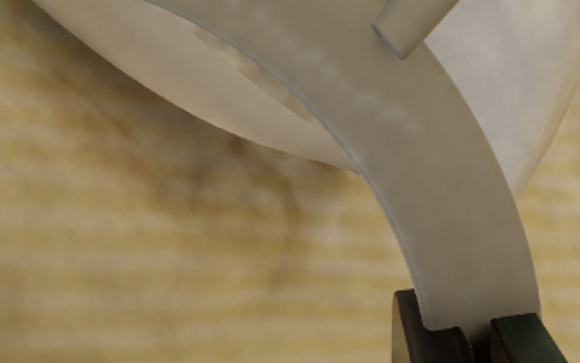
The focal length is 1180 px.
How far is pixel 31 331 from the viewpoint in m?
0.233

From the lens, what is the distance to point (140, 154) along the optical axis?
253 mm

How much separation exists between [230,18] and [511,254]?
5.0cm

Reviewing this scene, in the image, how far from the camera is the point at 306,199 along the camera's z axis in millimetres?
272

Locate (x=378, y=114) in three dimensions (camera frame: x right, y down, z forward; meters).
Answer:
(0.011, -0.008, 0.146)

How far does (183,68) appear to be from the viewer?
21.5cm

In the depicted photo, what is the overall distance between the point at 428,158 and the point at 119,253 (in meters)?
0.112

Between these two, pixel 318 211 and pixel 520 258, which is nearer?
pixel 520 258

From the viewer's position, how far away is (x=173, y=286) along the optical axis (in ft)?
0.830

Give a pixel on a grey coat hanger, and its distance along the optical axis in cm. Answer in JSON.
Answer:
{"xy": [473, 277], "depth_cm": 15.4}

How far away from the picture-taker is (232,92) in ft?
0.701

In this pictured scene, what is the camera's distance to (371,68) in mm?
144

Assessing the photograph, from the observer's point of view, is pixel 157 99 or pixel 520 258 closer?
pixel 520 258

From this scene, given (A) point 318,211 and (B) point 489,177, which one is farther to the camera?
(A) point 318,211

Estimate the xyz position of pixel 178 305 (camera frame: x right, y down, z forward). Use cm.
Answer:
(-2.4, 2.6, 25.4)

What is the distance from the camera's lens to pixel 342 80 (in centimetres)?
14.4

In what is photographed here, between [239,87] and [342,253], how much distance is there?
78mm
